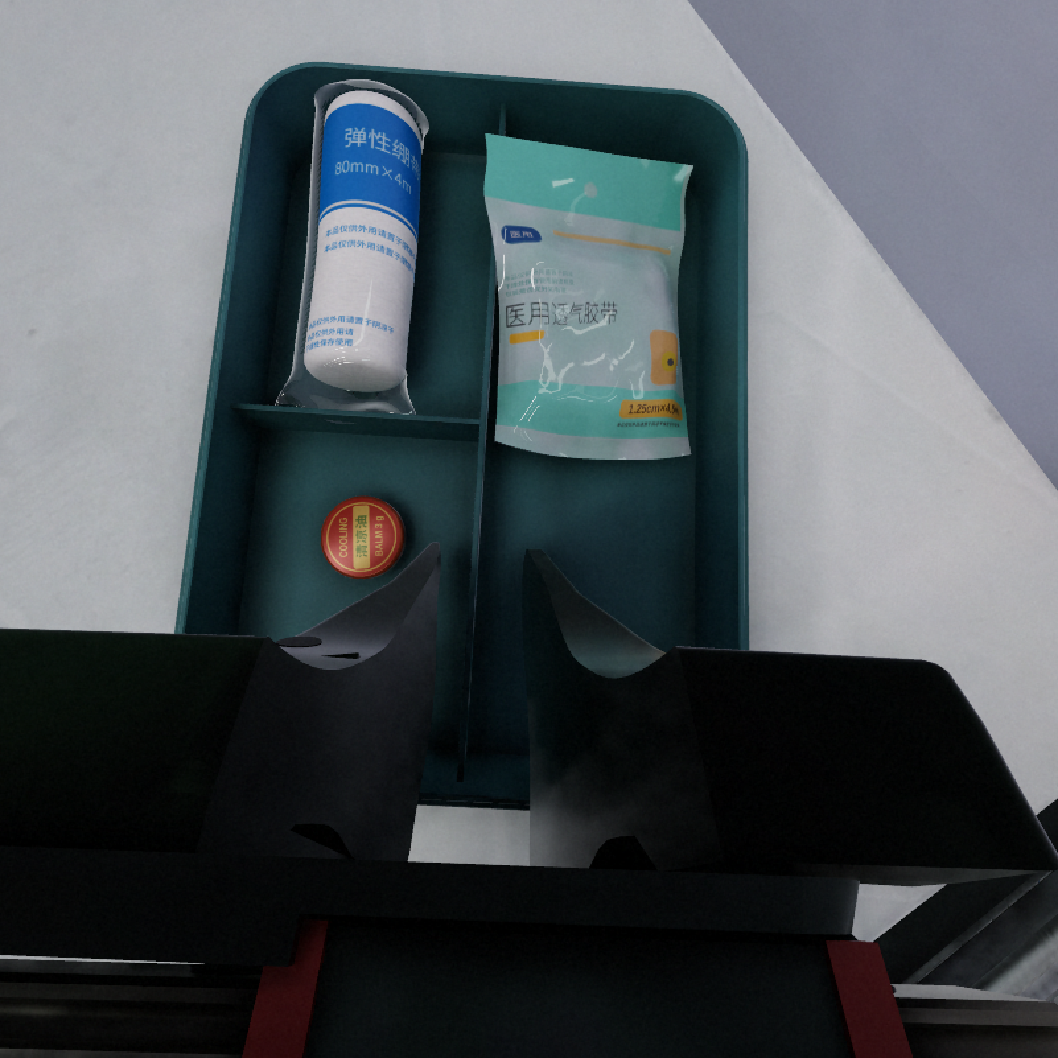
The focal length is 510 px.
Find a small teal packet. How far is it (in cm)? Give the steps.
Location: (597, 248)
Edge pixels: (585, 458), (588, 149)
Size in the image = sqrt((588 - 585)**2 + (458 - 149)**2) = 309 px
Physical size ~ 10.1 cm
Distance from the camera = focal length * physical size / size in the image = 510 * 10.1 / 309 = 16.7 cm
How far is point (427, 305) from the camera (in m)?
0.178
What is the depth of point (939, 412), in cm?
18.0
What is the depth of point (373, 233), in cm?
14.8
